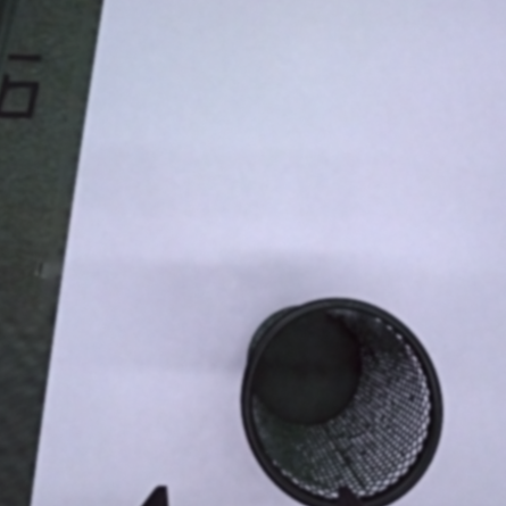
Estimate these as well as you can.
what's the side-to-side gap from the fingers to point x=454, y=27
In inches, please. 7.1 in right
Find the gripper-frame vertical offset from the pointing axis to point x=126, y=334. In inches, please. 0.8 in down
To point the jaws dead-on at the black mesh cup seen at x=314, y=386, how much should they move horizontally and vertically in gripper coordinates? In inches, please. 1.8 in right and 2.1 in down
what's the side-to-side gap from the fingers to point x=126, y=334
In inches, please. 3.6 in left
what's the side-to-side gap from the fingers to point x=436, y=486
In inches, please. 5.0 in right
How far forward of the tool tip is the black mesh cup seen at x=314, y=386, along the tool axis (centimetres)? 12.7 cm
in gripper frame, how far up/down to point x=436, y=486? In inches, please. 4.6 in down
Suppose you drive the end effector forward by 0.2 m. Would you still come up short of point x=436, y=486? no
